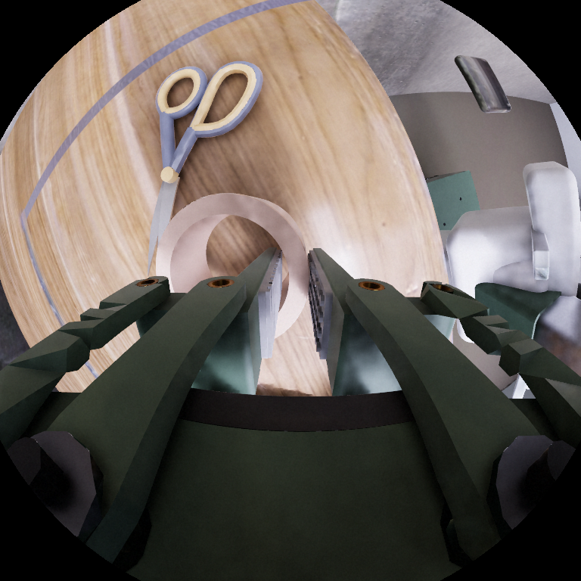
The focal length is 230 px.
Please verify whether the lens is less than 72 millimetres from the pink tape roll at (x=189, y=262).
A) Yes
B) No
B)
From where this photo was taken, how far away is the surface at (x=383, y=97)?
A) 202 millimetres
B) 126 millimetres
B)
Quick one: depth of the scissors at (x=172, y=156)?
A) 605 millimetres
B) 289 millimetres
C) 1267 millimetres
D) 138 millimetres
D)
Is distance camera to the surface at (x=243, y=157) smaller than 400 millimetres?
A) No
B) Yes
B)
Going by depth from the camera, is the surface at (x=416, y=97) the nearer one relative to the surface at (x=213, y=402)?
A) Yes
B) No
B)
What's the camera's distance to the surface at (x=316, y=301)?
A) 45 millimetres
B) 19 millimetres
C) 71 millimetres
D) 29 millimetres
C)
